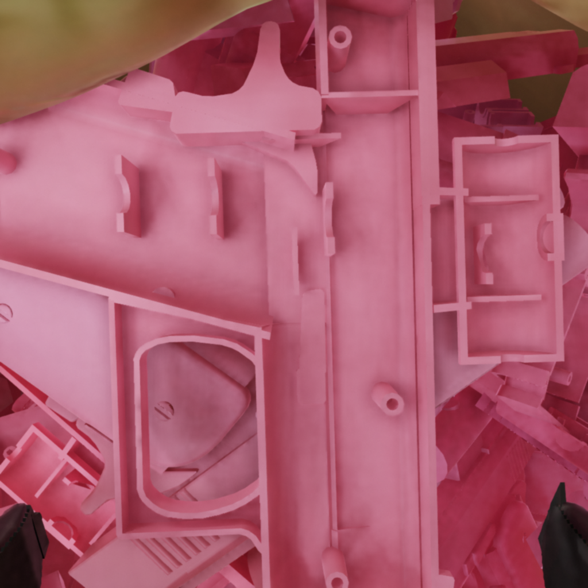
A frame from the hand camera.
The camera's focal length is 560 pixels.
The surface at 295,136 lies at roughly 0.113 metres from the camera.
The 3D distance between the surface at 70,47 and the surface at 33,130 comes to 0.037 metres.
From the lens, the surface at 557,337 is about 0.111 metres away.
From the viewpoint of this photo, the surface at 424,269 is 0.110 metres away.
Comparing the surface at 337,313 with the surface at 70,47, the object at greater depth is the surface at 337,313.
From the viewpoint of this photo, the surface at 513,281 is 0.118 metres away.
The real-world distance between the surface at 337,313 and the surface at 557,337 is approximately 0.044 metres.
Straight-line distance, the surface at 513,281 to the surface at 295,136: 0.055 metres.
